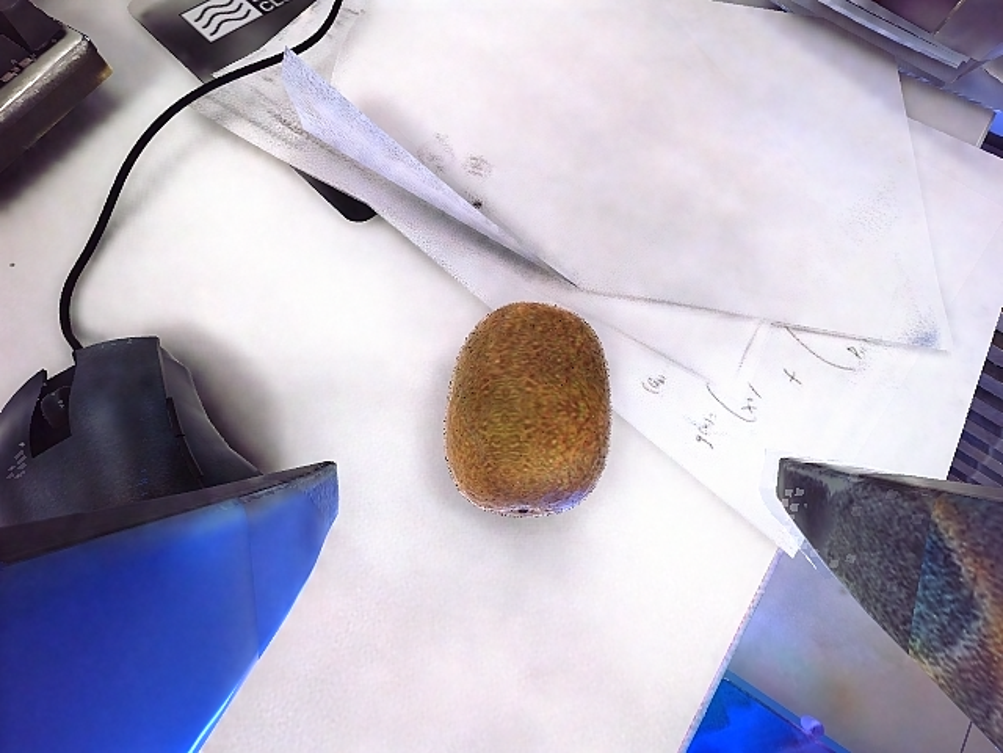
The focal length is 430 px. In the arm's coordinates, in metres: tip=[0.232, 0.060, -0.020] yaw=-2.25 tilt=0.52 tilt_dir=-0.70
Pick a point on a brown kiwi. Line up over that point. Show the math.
Brown kiwi: at (528, 383)
Spot straight below the gripper: (540, 492)
Offset right in the picture ≈ -0.003 m
Offset up in the picture ≈ 0.028 m
Picture right, in the arm's axes = (cos(yaw), sin(yaw)) = (cos(-2.25), sin(-2.25)) = (-0.628, -0.778)
Picture up, in the arm's axes = (-sin(yaw), cos(yaw)) = (0.778, -0.628)
Move = offset right * picture right + offset up * picture up = -0.003 * (-0.628, -0.778) + 0.028 * (0.778, -0.628) = (0.024, -0.015) m
New position = tip + move = (0.232, 0.060) + (0.024, -0.015) = (0.256, 0.045) m
Distance to move = sqrt(0.024^2 + (-0.015)^2) = 0.028 m
Lined up to begin with (within 0.02 m)? 0.028 >= 0.02, so no
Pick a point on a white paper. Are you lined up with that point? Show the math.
White paper: at (682, 198)
Spot straight below the gripper: (540, 492)
Offset right in the picture ≈ 0.075 m
Offset up in the picture ≈ 0.140 m
Picture right, in the arm's axes = (cos(yaw), sin(yaw)) = (cos(-2.25), sin(-2.25)) = (-0.628, -0.778)
Picture up, in the arm's axes = (-sin(yaw), cos(yaw)) = (0.778, -0.628)
Move = offset right * picture right + offset up * picture up = 0.075 * (-0.628, -0.778) + 0.140 * (0.778, -0.628) = (0.062, -0.146) m
New position = tip + move = (0.232, 0.060) + (0.062, -0.146) = (0.294, -0.086) m
Distance to move = sqrt(0.062^2 + (-0.146)^2) = 0.159 m
Lined up (within 0.02 m)? 0.159 >= 0.02, so no
